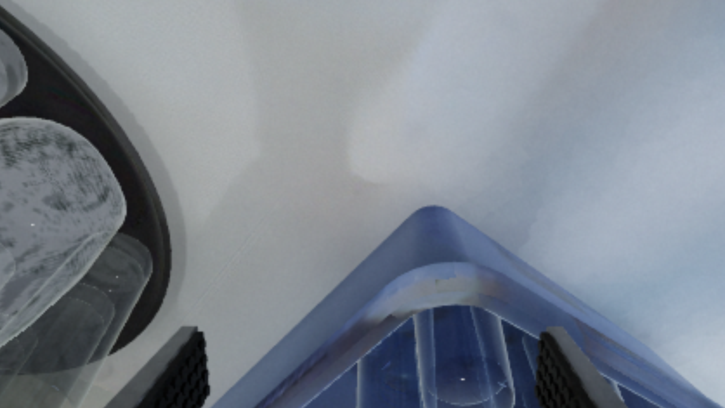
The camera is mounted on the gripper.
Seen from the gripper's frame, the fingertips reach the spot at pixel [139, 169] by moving 15.9 centimetres to the left, 2.1 centimetres up and 16.1 centimetres forward.
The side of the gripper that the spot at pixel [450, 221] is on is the right.
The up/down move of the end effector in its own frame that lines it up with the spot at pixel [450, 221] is 1.4 centimetres down.
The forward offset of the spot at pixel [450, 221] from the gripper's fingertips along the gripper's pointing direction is 16.0 centimetres.
